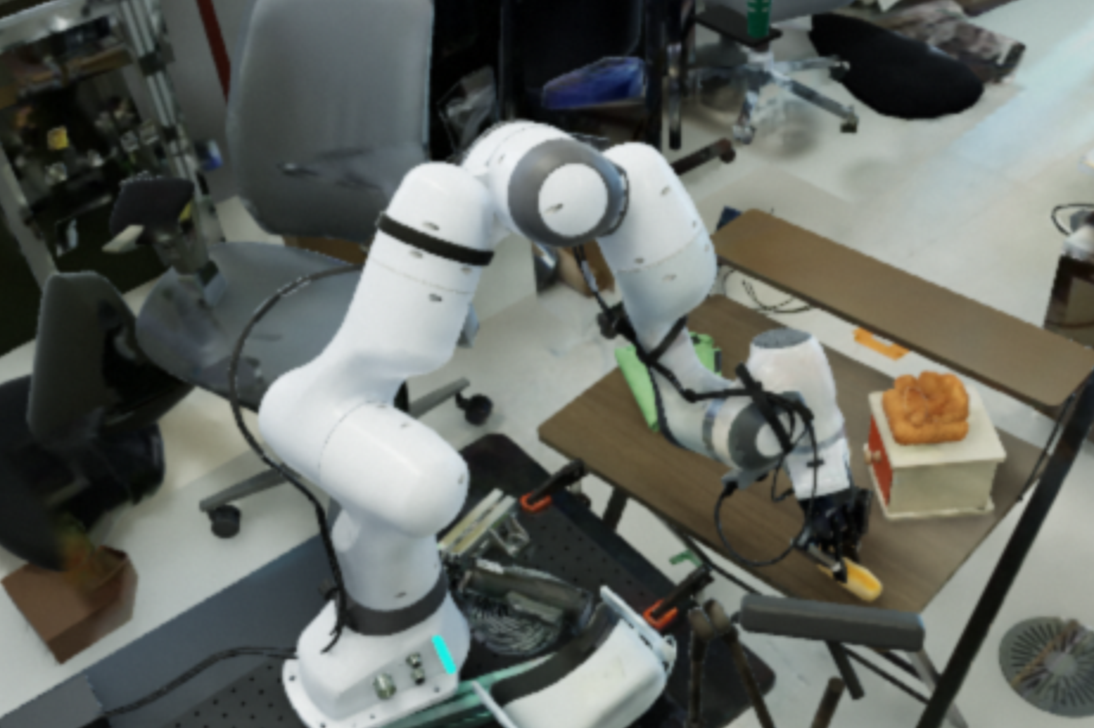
Input: Is it the white headset at 594,684 or the white wooden box at 926,470 that's closer to the camera?
Output: The white headset.
Input: Could a parallel gripper set to 0.06 meters close around the orange plush toy at 948,397?
Output: Nope.
